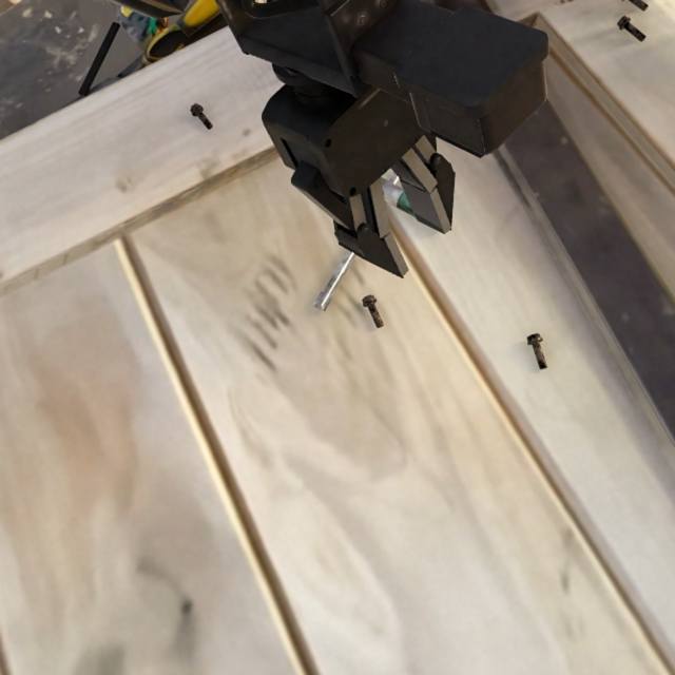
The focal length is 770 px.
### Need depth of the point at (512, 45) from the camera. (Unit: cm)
29.5 cm.

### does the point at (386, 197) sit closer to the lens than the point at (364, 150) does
Nope.

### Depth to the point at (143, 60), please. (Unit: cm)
88.4 cm.

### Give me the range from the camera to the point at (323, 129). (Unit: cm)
37.5 cm.

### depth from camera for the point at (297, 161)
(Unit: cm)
42.1 cm.

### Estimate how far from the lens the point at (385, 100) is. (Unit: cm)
38.7 cm.

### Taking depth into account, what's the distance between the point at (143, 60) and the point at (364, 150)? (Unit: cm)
58.8 cm.

